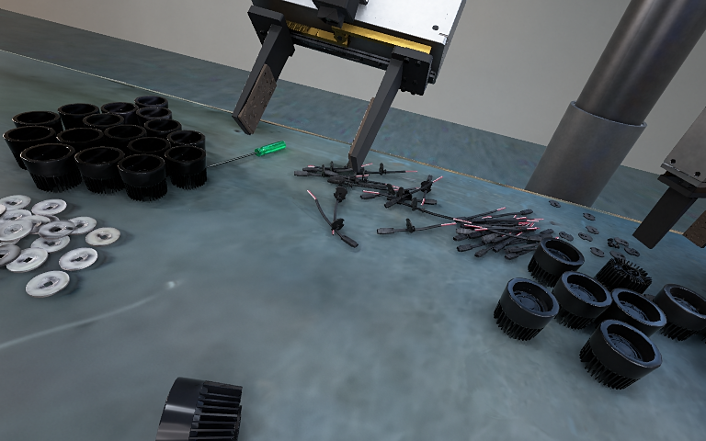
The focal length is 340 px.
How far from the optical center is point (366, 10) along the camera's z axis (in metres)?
0.238

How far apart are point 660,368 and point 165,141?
755 mm

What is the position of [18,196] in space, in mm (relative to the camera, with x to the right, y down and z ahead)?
(-456, -33, 469)

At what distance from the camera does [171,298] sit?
1.251 feet

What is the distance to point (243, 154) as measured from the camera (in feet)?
2.202

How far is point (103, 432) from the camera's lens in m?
0.271

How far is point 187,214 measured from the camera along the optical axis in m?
0.500

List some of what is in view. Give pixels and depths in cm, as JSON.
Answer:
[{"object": "glossy lamp housing", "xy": [51, 169], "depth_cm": 47.1}, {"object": "black cable", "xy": [409, 230], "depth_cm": 55.2}, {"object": "black cup housing", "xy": [521, 305], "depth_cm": 38.9}]

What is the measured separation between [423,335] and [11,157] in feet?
2.222

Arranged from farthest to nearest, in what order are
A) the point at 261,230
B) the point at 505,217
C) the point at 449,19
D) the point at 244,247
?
1. the point at 505,217
2. the point at 261,230
3. the point at 244,247
4. the point at 449,19

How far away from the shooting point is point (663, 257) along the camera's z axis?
0.618m

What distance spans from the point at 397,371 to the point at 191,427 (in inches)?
7.73

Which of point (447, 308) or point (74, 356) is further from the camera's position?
point (447, 308)

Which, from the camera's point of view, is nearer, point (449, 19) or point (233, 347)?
point (449, 19)

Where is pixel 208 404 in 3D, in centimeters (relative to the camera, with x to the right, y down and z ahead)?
(-10.6, 13.6, 25.3)

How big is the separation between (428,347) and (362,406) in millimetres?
104

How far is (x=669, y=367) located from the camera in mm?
417

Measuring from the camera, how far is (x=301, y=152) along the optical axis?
2.370ft
